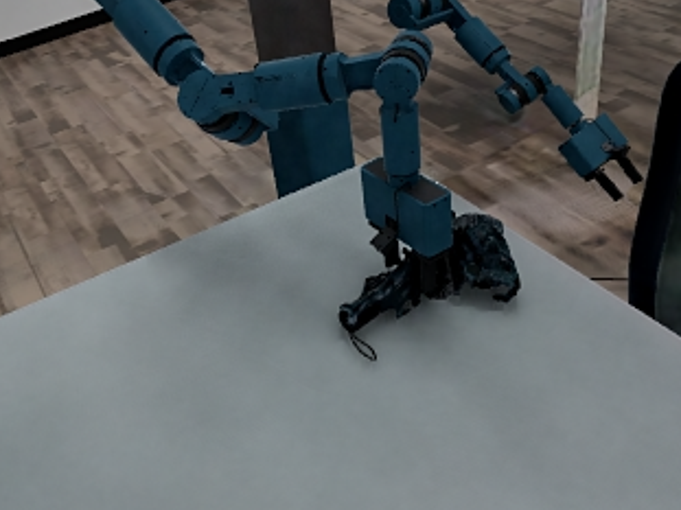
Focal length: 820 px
[INFO] depth of the spot at pixel (631, 224) (meters): 2.6
[INFO] real distance the spot at pixel (531, 469) to the spot at pixel (42, 491) (meters): 0.6
[INFO] camera range to the spot at pixel (42, 491) (meters): 1.0
